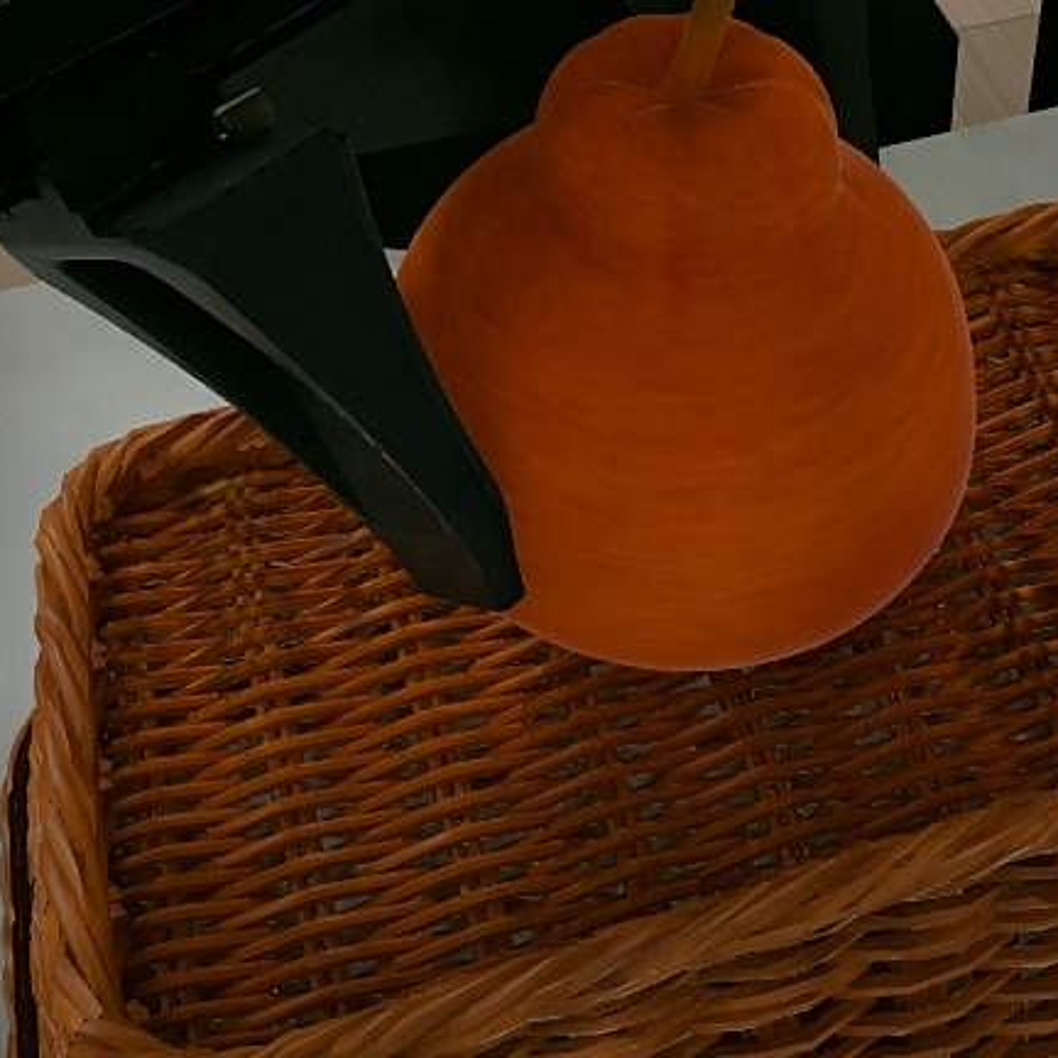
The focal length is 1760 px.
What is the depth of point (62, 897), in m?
0.241
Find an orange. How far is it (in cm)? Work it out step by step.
Position in the image: (711, 424)
Endpoints: (598, 34), (793, 653)
Apparent span = √((793 − 598)² + (653 − 34)²) = 649 px
Physical span ≈ 8.4 cm
Distance from the camera = focal length × physical span / apparent span = 1760 × 8.4 / 649 = 22.8 cm
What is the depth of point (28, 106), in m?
0.185
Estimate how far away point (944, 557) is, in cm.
29.1
